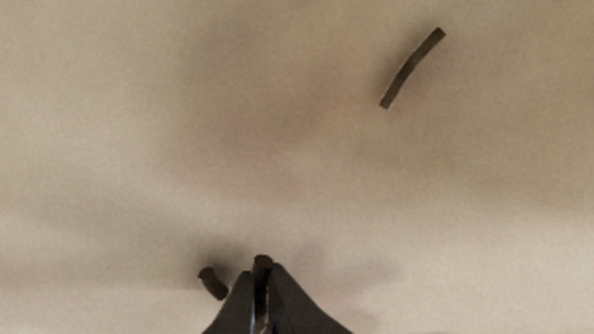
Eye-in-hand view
- Please determine how far apart point 512,30 and the insulation scrap at 399,76 are.
(A) 0.9 in (B) 0.4 in
- (A)
- i need the depth for the insulation scrap at 399,76
(A) 1.0 in (B) 1.8 in (C) 3.5 in (D) 0.5 in
- (C)
- Camera-to-point 563,257 range?
(A) 2.9 in (B) 4.8 in (C) 8.1 in (D) 13.4 in
- (B)
- Is point 563,251 in front of point 512,30, as seen from the camera?
(A) No (B) Yes
- (A)
- Please estimate how far point 16,289 lies from point 563,257.
(A) 11.2 in (B) 6.5 in (C) 19.3 in
- (B)
- quick q: point 14,123 farther from cam than point 16,289?
(A) Yes (B) No
- (B)
- From this vantage point, how far off is point 182,222?
(A) 4.0 in (B) 2.7 in (C) 6.0 in (D) 8.9 in
- (A)
